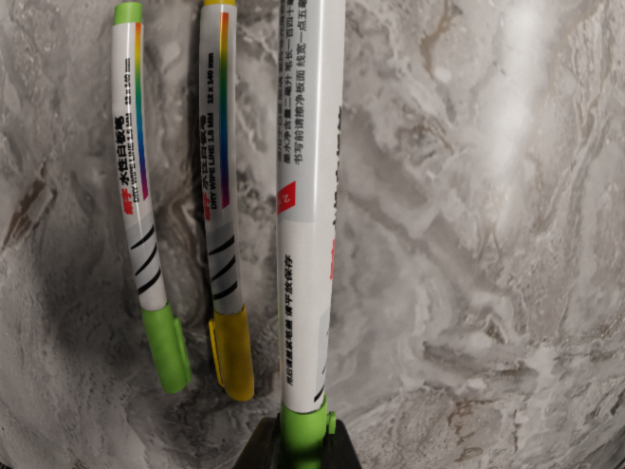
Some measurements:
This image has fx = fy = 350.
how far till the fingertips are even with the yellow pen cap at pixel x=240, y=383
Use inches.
~1.1 inches
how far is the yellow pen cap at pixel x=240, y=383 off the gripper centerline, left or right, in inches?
Left: 1.0 inches
